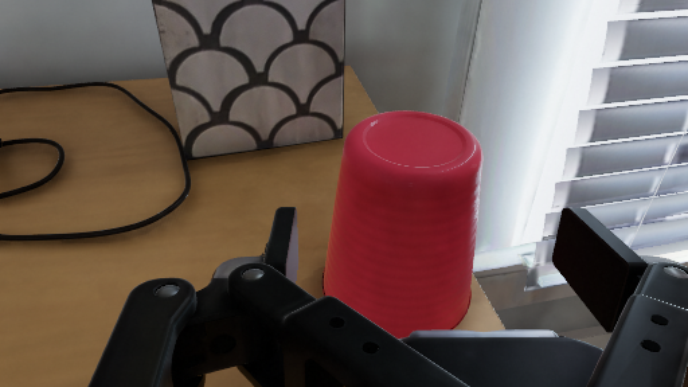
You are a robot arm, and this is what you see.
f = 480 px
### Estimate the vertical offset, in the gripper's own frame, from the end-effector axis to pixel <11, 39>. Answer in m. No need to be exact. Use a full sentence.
The gripper's vertical error to pixel <11, 39>, expressed in its own frame, is 0.03 meters up.

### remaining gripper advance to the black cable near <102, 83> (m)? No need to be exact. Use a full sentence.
The remaining forward travel before the fingers are even with the black cable near <102, 83> is 0.26 meters.

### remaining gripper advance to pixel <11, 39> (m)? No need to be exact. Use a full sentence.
The remaining forward travel before the fingers are even with pixel <11, 39> is 0.30 meters.

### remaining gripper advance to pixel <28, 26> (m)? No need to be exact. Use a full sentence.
The remaining forward travel before the fingers are even with pixel <28, 26> is 0.30 meters.

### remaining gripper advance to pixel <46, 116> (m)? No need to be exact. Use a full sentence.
The remaining forward travel before the fingers are even with pixel <46, 116> is 0.22 meters.

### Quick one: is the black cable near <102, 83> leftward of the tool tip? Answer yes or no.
yes

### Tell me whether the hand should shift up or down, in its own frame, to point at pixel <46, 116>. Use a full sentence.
To aim directly at pixel <46, 116>, the end effector must shift, in its own frame, down.

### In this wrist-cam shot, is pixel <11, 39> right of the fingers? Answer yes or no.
no

